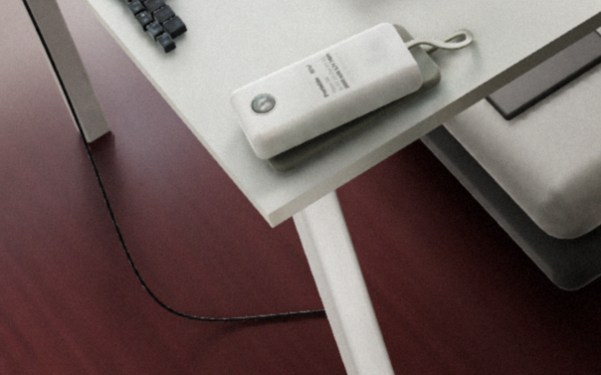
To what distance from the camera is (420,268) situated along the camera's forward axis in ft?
8.968

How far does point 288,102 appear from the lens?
189.8 cm

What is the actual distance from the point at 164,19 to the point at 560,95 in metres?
0.682

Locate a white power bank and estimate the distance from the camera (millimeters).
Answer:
[323,80], 1905 millimeters

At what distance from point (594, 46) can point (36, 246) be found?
743mm

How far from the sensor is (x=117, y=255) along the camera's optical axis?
283.9cm

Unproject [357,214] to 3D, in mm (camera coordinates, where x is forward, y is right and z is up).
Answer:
(2800, 68, -32)

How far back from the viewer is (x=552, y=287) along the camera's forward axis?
2.678 meters

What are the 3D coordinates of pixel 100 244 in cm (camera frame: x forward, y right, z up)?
(285.5, -24.3, -6.9)

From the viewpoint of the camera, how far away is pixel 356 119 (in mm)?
1911

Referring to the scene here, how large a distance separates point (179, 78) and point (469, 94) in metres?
0.253

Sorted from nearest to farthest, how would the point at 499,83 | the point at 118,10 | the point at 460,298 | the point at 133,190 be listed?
1. the point at 499,83
2. the point at 118,10
3. the point at 460,298
4. the point at 133,190

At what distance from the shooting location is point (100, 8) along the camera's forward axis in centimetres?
206.4

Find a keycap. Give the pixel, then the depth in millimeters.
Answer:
(172, 25), 2021 millimeters

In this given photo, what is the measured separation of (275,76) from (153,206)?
97.5 cm

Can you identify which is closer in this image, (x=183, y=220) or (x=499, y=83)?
(x=499, y=83)

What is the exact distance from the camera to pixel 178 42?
2020mm

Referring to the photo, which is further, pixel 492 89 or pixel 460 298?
pixel 460 298

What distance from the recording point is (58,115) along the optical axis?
2996 millimetres
